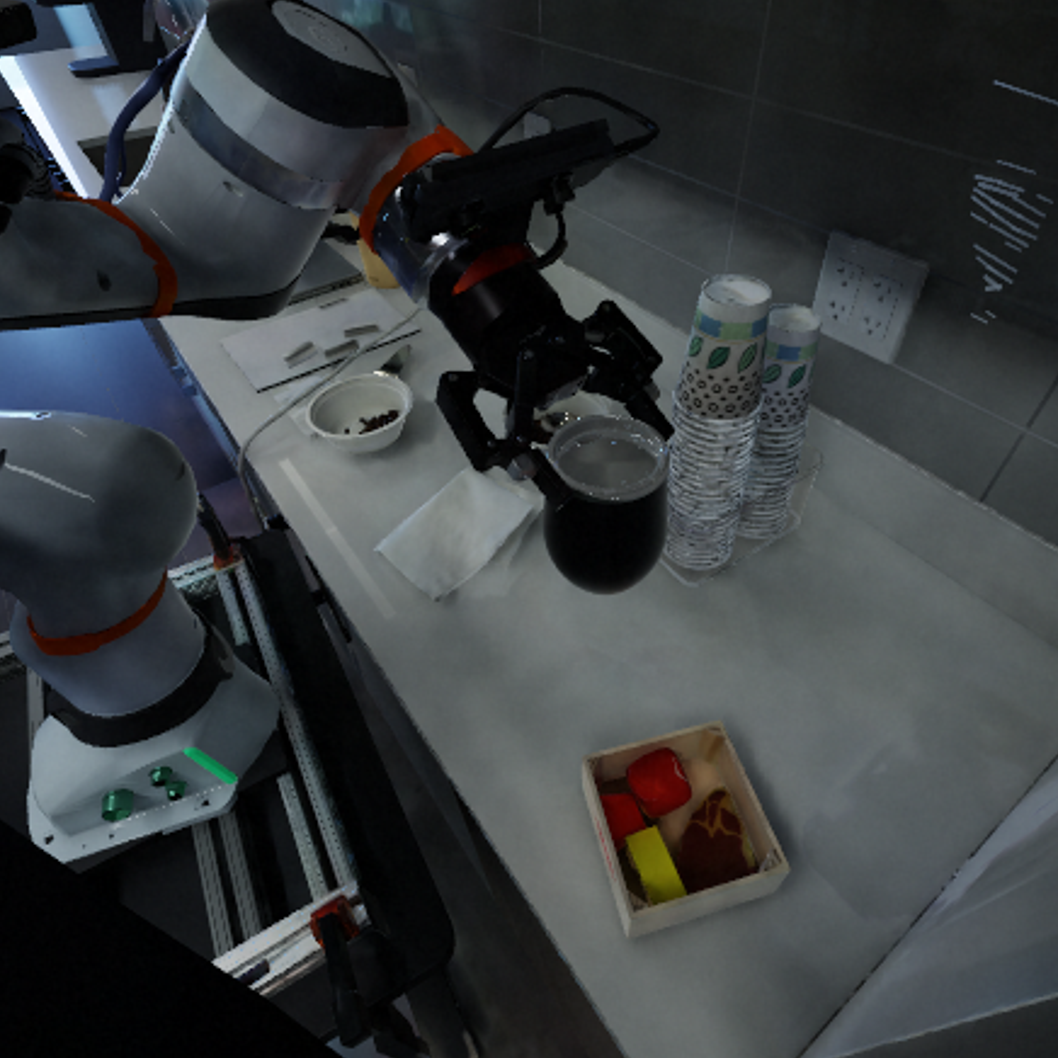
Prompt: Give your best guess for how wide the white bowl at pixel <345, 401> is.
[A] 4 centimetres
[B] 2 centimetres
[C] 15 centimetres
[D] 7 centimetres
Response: [C]

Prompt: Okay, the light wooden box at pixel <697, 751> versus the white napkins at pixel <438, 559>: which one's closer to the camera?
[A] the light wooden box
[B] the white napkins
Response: [A]

